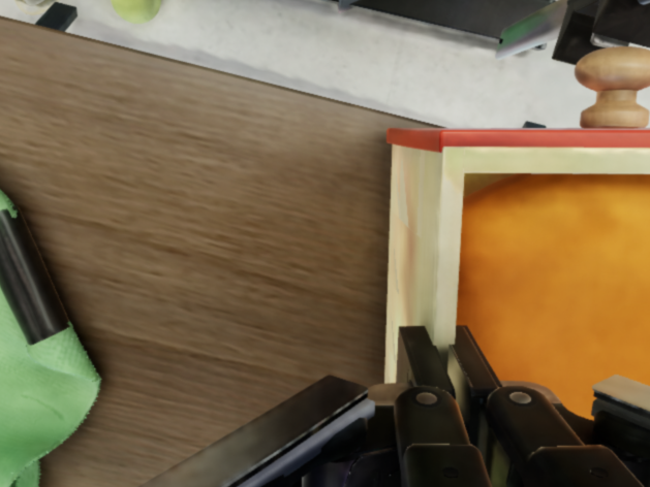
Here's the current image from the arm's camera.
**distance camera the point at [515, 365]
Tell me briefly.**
Depth: 17.9 cm.

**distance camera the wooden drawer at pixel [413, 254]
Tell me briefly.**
Depth: 18.4 cm.

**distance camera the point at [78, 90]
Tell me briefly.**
Depth: 23.6 cm.

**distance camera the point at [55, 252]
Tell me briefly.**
Depth: 24.7 cm.

